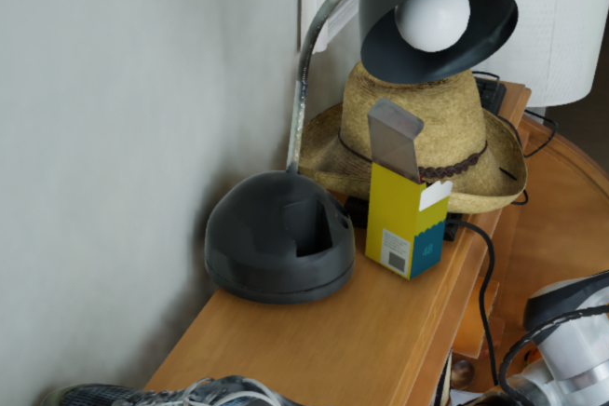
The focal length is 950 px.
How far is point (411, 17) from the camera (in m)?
0.710
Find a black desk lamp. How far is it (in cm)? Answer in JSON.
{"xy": [270, 247], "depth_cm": 95.2}
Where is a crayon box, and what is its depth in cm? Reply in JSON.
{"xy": [400, 247], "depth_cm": 101.1}
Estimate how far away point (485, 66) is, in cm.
161.4
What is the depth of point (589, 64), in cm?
165.5
